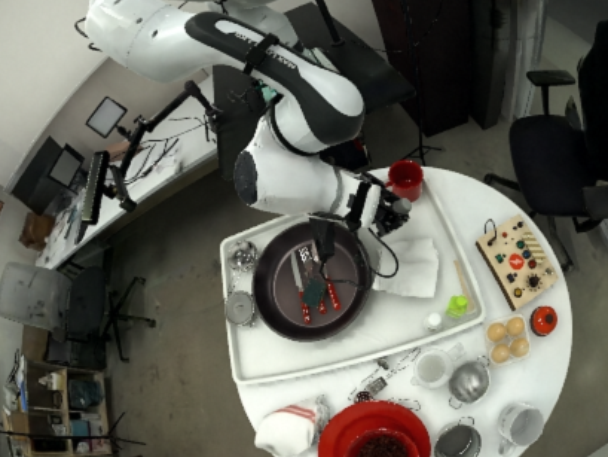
**So how far away from us is the mesh chair near [82, 322] in this picture in cm?**
137.8

**I want the one farther from the camera, the striped towel near [281, 441] or the frying pan near [275, 276].**
frying pan

**Need depth of the office chair near [596, 170] from the camera. (in cm)**
71.6

**Ranking the spot at pixel [284, 60] and the spot at pixel [559, 362] by distance from the camera, which comes out farther?**
spot at pixel [559, 362]

**What's the camera's distance to the red round call bell near [544, 325] in cm?**
44.6

